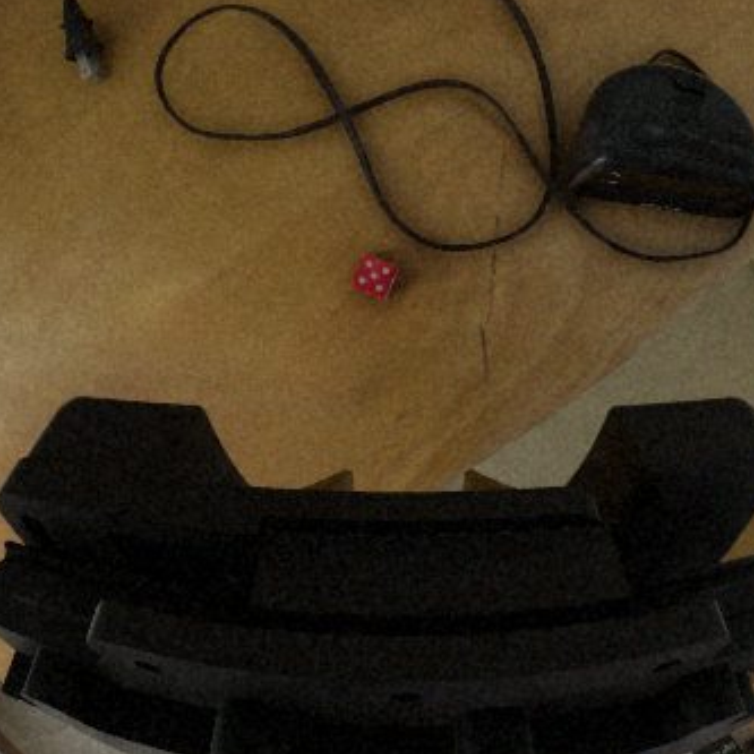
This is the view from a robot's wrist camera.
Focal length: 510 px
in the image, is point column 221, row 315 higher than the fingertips Yes.
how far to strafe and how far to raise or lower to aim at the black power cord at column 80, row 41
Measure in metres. Jog 0.172 metres left and 0.146 metres up.
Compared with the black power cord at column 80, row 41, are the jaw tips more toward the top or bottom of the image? The jaw tips are closer to the bottom edge than the black power cord at column 80, row 41.
